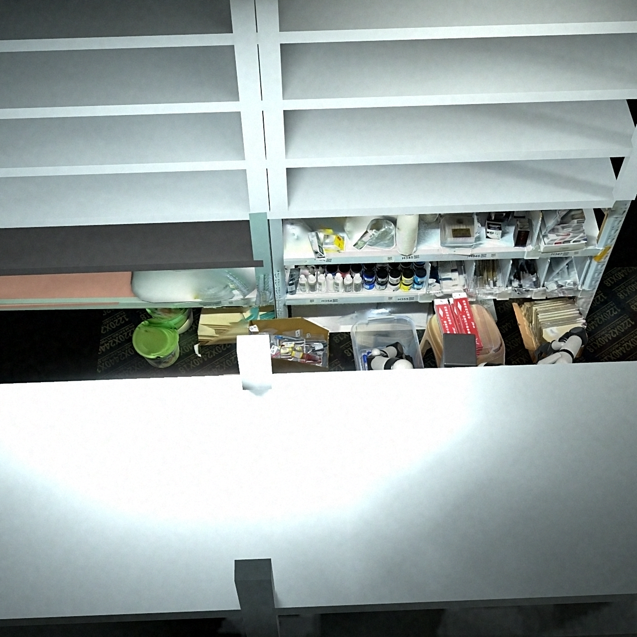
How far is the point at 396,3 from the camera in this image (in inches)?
129.90

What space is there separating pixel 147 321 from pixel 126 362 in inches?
8.85

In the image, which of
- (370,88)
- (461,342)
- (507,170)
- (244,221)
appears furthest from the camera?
(244,221)

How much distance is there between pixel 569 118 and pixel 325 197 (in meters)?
1.026

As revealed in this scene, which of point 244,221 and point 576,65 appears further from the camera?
point 244,221

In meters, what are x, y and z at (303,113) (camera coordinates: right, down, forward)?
(-0.059, -0.819, 3.851)

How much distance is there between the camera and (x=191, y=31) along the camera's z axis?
126.85 inches

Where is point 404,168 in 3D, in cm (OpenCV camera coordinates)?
(36.6, -63.7, 408.7)

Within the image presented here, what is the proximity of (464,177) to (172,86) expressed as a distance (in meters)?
1.294

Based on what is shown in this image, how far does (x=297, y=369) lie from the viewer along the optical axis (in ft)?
14.848

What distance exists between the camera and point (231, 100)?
3464 mm

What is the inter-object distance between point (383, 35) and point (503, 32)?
408mm

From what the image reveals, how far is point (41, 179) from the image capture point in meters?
4.062

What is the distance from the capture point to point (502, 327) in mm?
4743

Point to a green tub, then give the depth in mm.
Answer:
[148, 339], 4571 mm

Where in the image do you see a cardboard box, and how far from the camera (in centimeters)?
(303, 323), 456.3 centimeters

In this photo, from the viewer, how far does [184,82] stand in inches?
138.57

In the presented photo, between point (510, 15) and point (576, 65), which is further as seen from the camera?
point (576, 65)

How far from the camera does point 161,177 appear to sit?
13.334 ft
